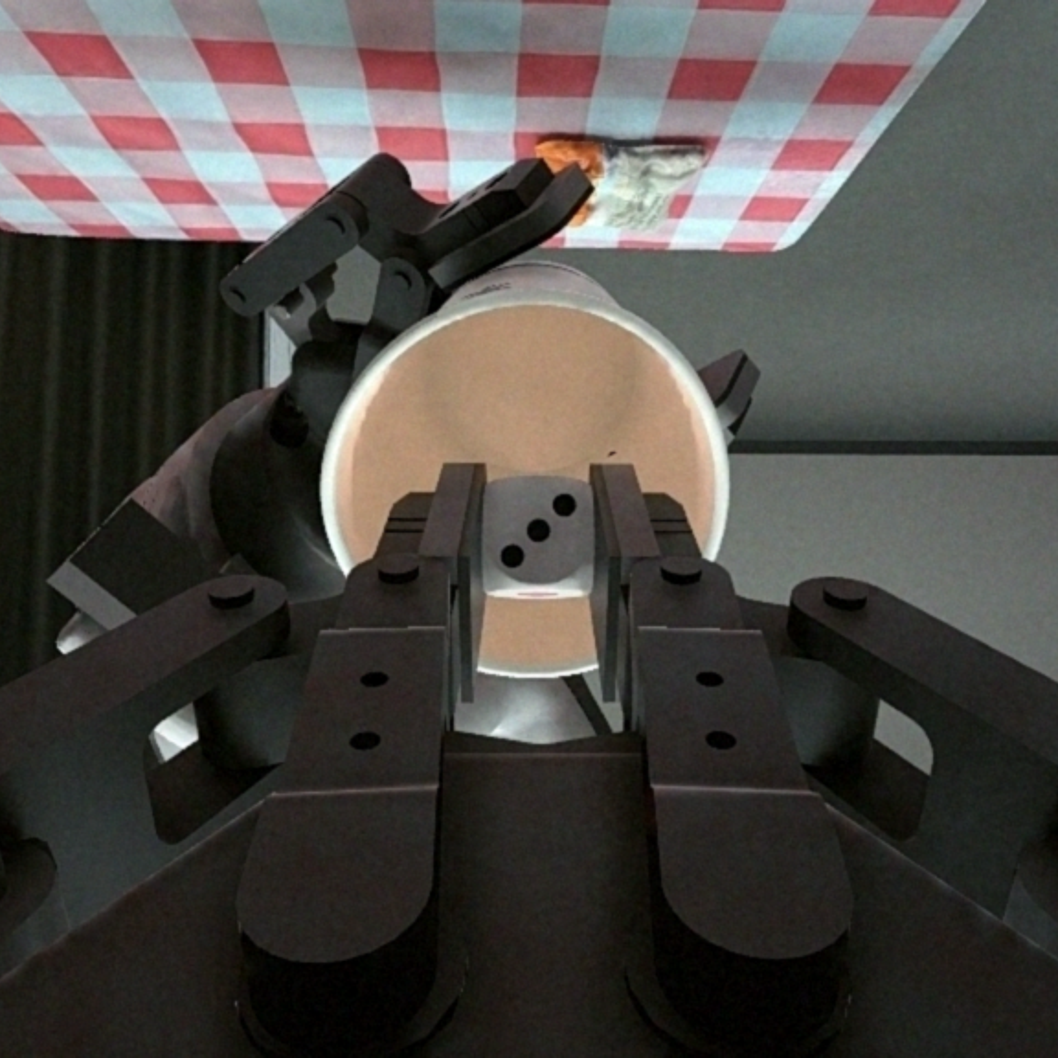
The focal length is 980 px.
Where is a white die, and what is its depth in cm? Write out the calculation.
Location: (517, 551)
Edge pixels: (538, 476), (538, 598)
Apparent size = 598 - 476 = 122 px
True size ≈ 2.0 cm
Depth = focal length × true size / apparent size = 980 × 2.0 / 122 = 16.1 cm
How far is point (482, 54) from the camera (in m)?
0.498
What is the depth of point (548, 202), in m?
0.201
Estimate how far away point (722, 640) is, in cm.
9.4
